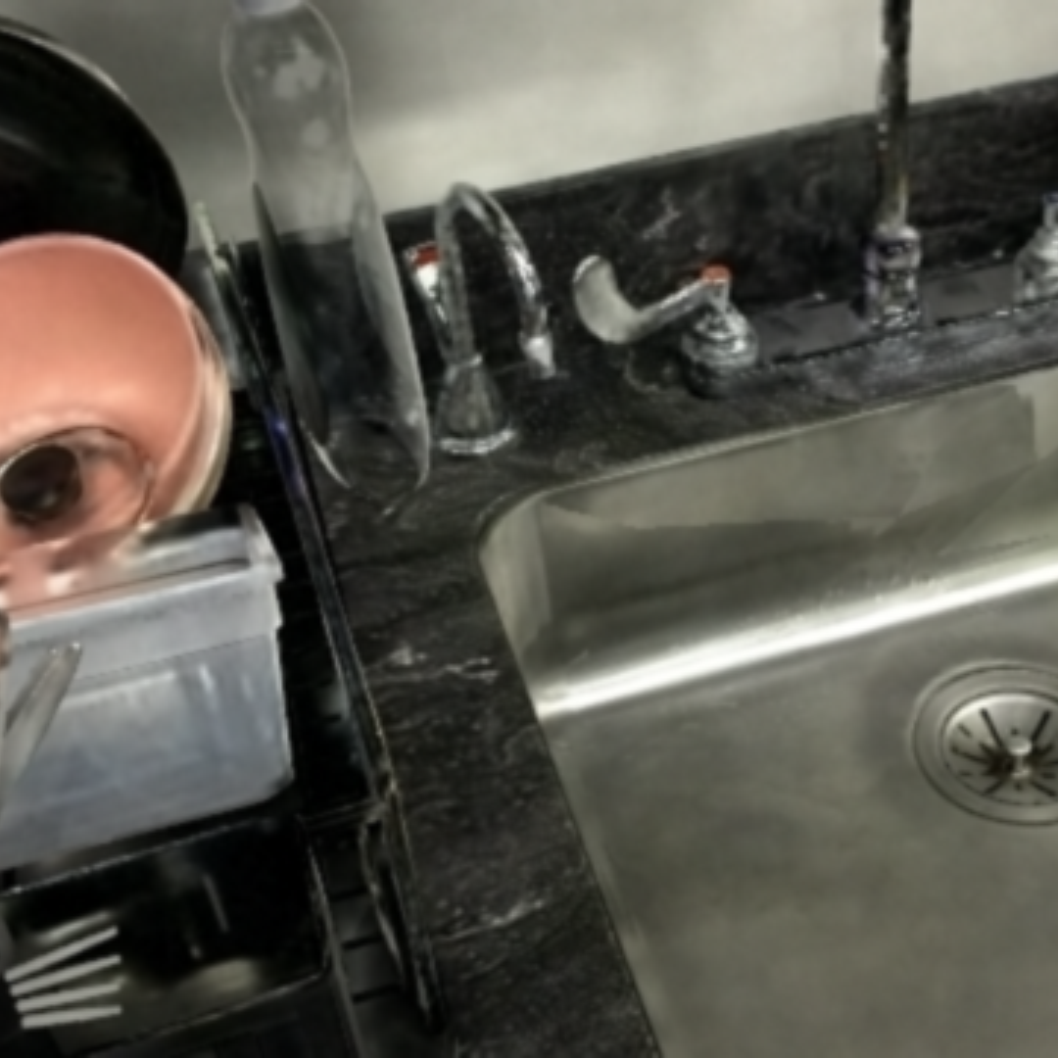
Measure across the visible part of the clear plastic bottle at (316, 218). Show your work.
Actual span ≈ 24.2 cm
Opposite edges: (267, 14), (386, 502)
Span in pixels = √((386 - 267)² + (502 - 14)²) = 502 px
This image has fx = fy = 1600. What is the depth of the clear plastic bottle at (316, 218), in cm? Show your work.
Distance from the camera = focal length × actual span / span in pixels = 1600 × 24.2 / 502 = 77.1 cm
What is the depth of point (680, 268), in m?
0.919
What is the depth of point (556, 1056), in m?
0.562
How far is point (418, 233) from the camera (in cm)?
85.7
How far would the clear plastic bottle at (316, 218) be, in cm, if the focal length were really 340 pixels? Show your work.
Distance from the camera = focal length × actual span / span in pixels = 340 × 24.2 / 502 = 16.4 cm
